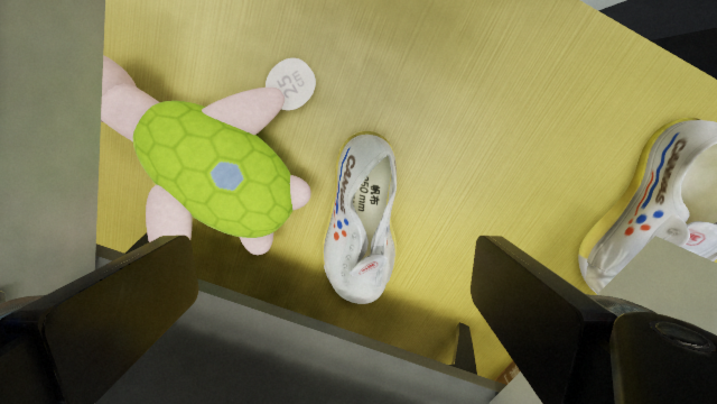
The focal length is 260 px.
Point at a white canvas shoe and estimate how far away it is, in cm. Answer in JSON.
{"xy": [344, 257], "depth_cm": 32.7}
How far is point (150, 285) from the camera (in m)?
0.063
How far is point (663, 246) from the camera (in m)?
0.223
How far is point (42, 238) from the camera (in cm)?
19.5
